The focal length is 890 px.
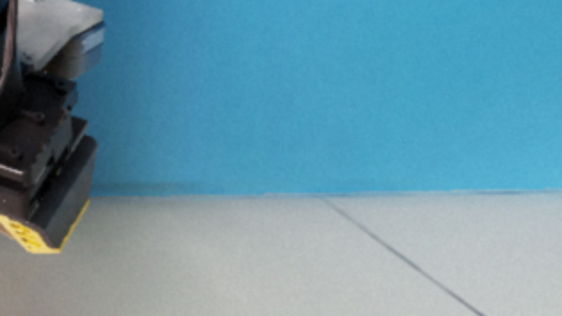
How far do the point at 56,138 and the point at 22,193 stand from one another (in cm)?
2.9

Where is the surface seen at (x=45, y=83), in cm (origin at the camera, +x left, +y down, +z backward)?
(11.0, -3.5, -40.6)

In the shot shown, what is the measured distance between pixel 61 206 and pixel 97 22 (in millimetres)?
103

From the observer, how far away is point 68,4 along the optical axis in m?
0.454

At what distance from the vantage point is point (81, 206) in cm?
44.0

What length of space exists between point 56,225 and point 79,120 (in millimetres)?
53

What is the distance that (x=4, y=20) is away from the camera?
35.9cm

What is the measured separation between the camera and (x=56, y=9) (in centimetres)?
44.1

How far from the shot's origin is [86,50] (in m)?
0.448

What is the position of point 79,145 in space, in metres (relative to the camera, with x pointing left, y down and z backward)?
(0.098, -0.006, -0.427)

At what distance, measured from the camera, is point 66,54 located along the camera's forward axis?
438mm

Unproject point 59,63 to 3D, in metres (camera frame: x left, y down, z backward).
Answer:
(0.111, -0.048, -0.440)

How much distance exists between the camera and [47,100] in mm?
400

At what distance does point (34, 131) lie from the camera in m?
0.386

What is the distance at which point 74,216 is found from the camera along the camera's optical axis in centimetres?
43.4
